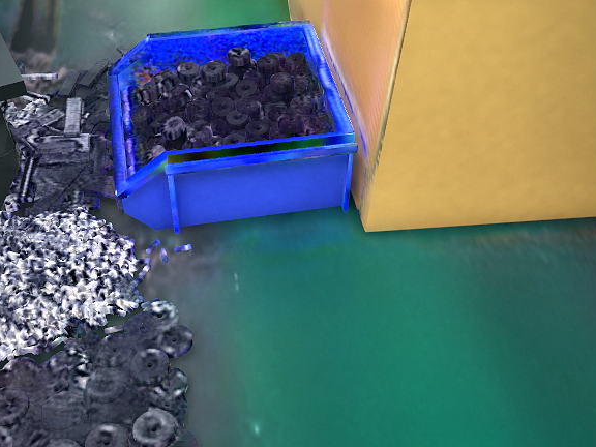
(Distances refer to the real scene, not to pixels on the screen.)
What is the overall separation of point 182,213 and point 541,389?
22.1 cm

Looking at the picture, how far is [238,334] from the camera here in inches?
16.37

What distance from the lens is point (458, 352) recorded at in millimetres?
413

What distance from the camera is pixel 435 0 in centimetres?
35.8

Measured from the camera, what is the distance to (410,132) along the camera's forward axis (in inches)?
16.31

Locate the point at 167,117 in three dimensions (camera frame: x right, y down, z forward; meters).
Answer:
(-0.081, -0.065, 0.479)

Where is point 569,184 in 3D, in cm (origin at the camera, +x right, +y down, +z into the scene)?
(15.9, -2.3, 45.7)

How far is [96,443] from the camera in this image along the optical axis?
1.183 feet

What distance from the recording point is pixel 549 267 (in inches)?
17.89

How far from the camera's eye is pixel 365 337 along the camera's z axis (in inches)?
16.42

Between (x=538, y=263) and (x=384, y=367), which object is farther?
(x=538, y=263)

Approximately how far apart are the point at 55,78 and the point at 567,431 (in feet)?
1.336

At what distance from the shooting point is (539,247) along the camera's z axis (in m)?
0.465

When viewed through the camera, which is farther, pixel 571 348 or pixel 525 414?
pixel 571 348

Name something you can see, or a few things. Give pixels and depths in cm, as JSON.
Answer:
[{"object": "dark strip", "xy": [96, 71], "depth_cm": 55.3}]

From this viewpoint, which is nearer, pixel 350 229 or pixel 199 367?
pixel 199 367

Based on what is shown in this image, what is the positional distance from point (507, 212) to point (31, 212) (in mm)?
286

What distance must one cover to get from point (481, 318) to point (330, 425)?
0.354 ft
